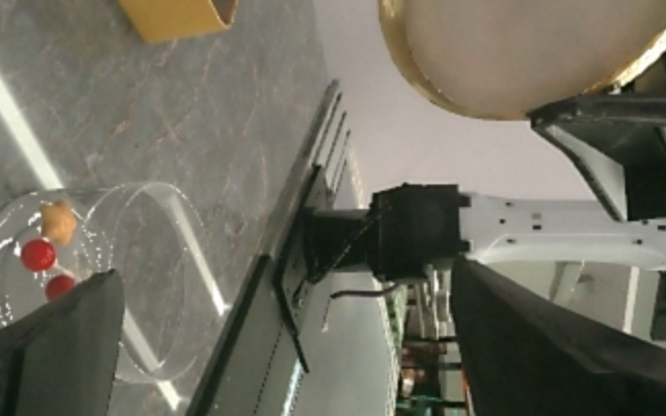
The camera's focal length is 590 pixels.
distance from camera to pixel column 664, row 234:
523 millimeters
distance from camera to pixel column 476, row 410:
134 millimeters
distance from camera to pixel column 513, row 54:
174 millimeters
